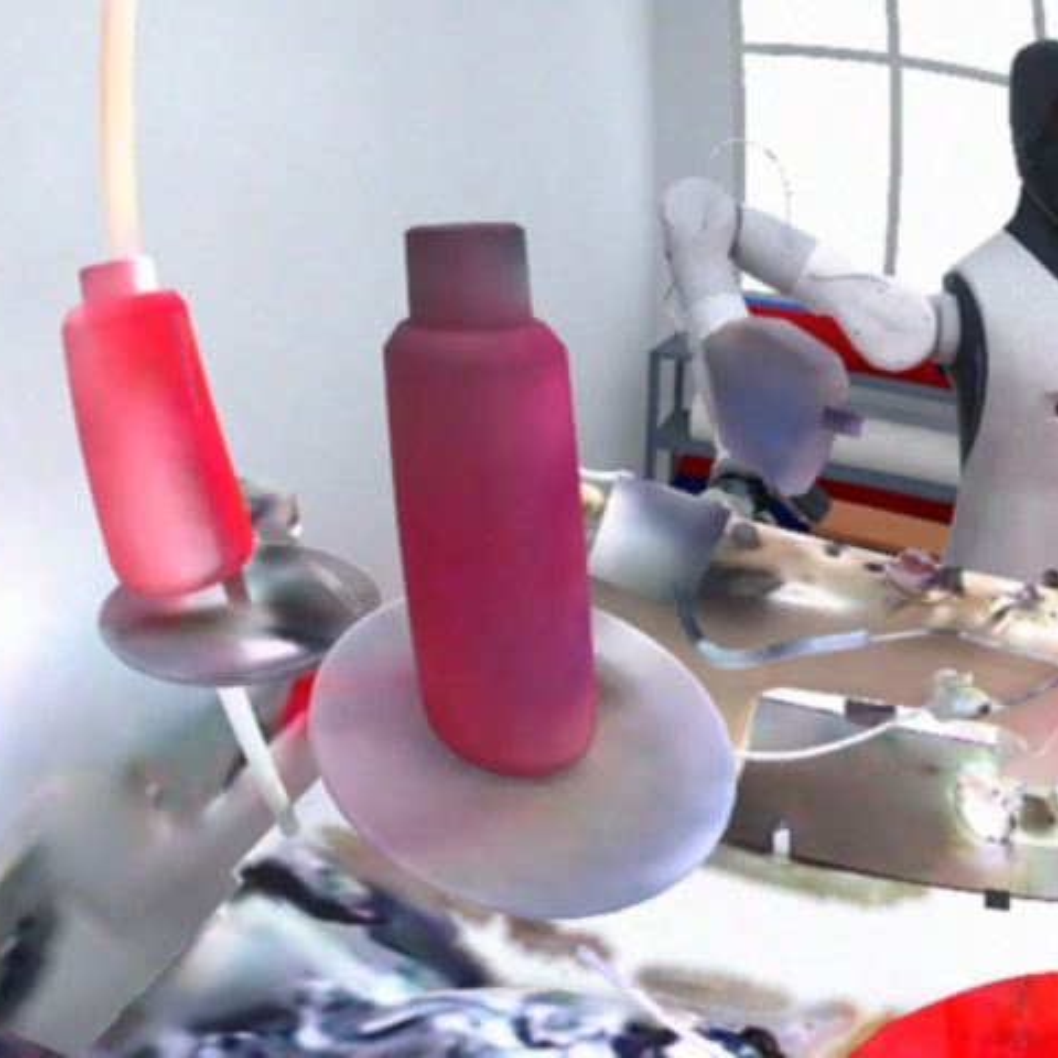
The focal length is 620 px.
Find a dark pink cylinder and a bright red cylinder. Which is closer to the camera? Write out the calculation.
Dark pink cylinder: pixel (452, 523), depth ≈ 10.8 cm
Bright red cylinder: pixel (146, 525), depth ≈ 16.5 cm
Depths: 10.8 < 16.5
Closer: dark pink cylinder
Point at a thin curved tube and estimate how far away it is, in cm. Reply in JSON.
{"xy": [717, 655], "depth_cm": 35.3}
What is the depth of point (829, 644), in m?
0.34
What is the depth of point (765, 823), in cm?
44.0
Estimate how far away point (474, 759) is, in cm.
13.3
